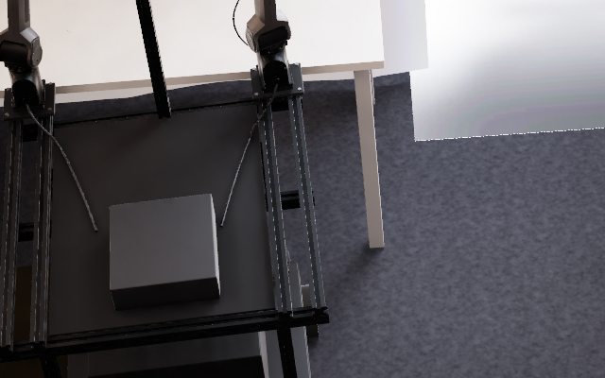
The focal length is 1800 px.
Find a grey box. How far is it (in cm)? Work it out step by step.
Pixel: (148, 251)
Edges: (109, 258), (217, 245)
Span in the image = sqrt((217 - 109)^2 + (258 - 245)^2) = 109 px
Real span ≈ 23.5 cm
Distance = focal length * real span / span in the image = 1800 * 23.5 / 109 = 388.1 cm
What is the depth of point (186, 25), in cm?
453.8
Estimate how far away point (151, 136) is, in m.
4.28
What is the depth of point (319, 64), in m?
4.38
